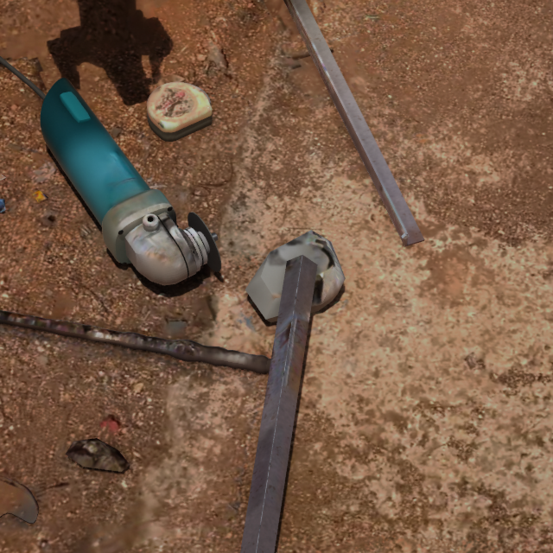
- How far back from the lens is the long grey metal bar located at 301,299? Answer in feet. Format: JSON
- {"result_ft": 7.7}
- How far away from the viewer does the cream tape measure located at 173,110 sit? Answer in feet. Format: JSON
- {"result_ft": 8.3}
- Let me know the depth of the teal angle grinder located at 149,232. Answer in feet. Format: JSON
- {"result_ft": 7.8}
- In this photo, does the small dark debris located at 111,460 lie less than 5 feet from the point the shot was taken from? Format: JSON
- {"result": false}
